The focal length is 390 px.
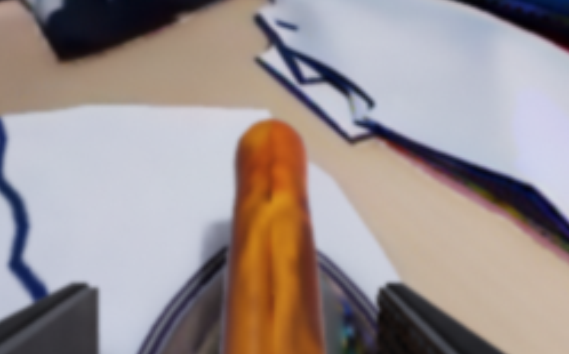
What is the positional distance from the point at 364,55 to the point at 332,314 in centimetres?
25.7

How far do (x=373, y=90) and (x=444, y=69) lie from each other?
2.74 inches

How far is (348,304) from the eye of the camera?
0.197m

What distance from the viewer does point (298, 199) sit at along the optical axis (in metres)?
0.136

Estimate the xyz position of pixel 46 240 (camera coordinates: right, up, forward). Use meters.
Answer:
(-0.153, -0.041, 0.241)

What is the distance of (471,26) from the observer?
1.411ft

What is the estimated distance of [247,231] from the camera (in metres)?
0.123

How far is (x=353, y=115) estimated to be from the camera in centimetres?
33.6

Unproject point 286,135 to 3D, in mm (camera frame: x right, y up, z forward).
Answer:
(0, 16, 158)

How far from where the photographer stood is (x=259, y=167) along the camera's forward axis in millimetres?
144

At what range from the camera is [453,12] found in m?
0.456

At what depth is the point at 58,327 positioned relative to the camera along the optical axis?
0.254 ft

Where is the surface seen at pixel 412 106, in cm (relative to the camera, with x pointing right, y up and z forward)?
(9.9, 5.6, 31.7)

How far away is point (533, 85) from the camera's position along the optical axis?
34.9cm
